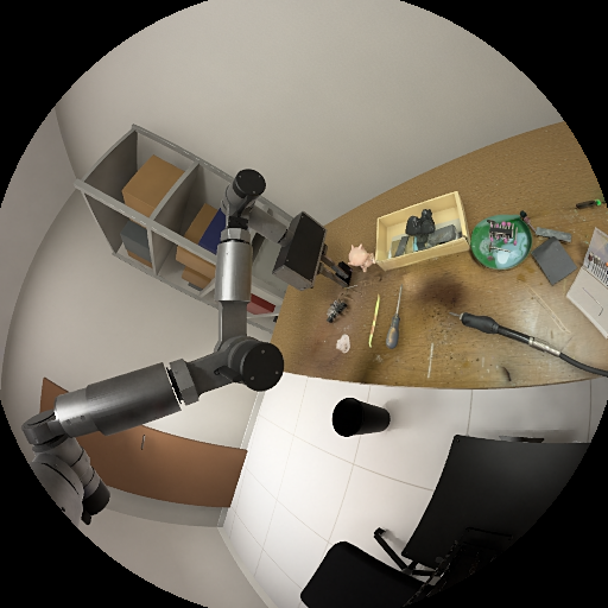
depth order the black tapered container at column 346, row 423 vs the open box at column 447, row 210 - farther: the black tapered container
pixel column 261, row 270-the green round tray at column 480, row 232 closer to camera: the green round tray at column 480, row 232
Distance (the black tapered container at column 346, row 423, pixel column 412, row 109): 129.4 cm
